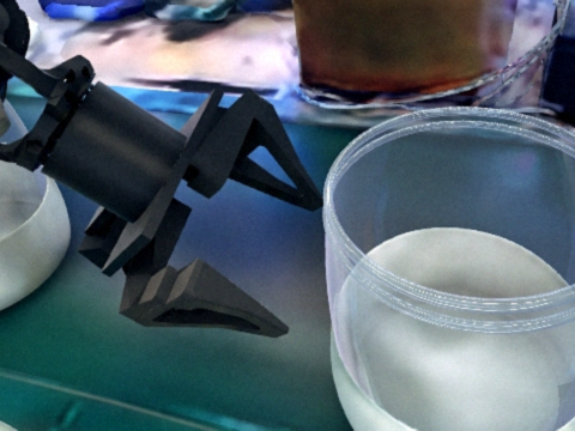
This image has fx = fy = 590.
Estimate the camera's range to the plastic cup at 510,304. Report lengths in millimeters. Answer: Around 234 mm
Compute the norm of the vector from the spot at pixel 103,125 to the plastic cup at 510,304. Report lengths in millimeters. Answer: Around 204 mm
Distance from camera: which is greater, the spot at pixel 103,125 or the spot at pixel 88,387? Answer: The spot at pixel 88,387
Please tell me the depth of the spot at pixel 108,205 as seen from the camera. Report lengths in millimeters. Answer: Around 308 mm
